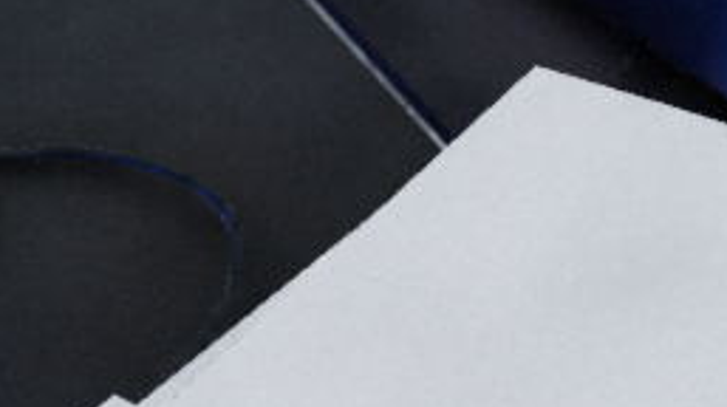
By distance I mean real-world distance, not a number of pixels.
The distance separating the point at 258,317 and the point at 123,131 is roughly 6.0 in.
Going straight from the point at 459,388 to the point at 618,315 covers 1.0 in.
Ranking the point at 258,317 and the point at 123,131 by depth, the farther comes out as the point at 123,131.
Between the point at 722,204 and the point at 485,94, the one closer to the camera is the point at 722,204.
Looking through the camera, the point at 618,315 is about 6.4 in away.
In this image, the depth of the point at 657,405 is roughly 6.0 in.
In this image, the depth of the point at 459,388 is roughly 6.1 in.
